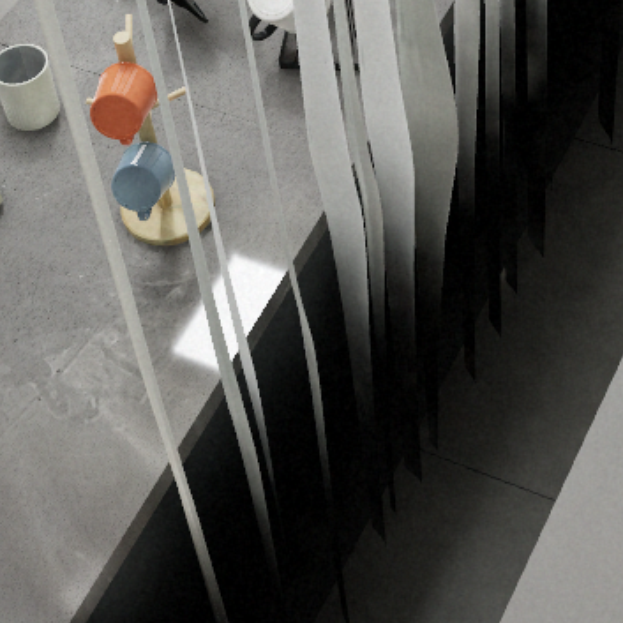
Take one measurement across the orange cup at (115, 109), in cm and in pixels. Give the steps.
Real span ≈ 9.5 cm
Opposite edges: (101, 134), (141, 67)
Span in the image = sqrt((141 - 101)^2 + (134 - 67)^2) = 78 px
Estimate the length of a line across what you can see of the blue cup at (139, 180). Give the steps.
Real span ≈ 9.5 cm
Opposite edges: (122, 206), (163, 146)
Span in the image = sqrt((163 - 122)^2 + (206 - 146)^2) = 73 px
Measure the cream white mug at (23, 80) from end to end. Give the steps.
Real span ≈ 12.3 cm
Opposite edges: (12, 45), (39, 128)
Span in the image = sqrt((39 - 12)^2 + (128 - 45)^2) = 87 px
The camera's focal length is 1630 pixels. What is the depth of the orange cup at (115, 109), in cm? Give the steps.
Depth = focal length * real span / span in the image = 1630 * 9.5 / 78 = 198.5 cm
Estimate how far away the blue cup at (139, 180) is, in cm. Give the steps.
Depth = focal length * real span / span in the image = 1630 * 9.5 / 73 = 212.1 cm
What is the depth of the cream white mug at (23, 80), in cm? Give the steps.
Depth = focal length * real span / span in the image = 1630 * 12.3 / 87 = 230.4 cm
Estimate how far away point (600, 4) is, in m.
3.187
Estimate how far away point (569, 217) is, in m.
3.174
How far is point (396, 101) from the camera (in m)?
2.102
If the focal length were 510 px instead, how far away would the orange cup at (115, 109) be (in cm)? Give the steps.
Depth = focal length * real span / span in the image = 510 * 9.5 / 78 = 62.1 cm
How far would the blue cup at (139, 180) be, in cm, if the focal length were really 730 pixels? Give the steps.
Depth = focal length * real span / span in the image = 730 * 9.5 / 73 = 95.0 cm
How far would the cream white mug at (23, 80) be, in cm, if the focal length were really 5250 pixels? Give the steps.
Depth = focal length * real span / span in the image = 5250 * 12.3 / 87 = 742.2 cm
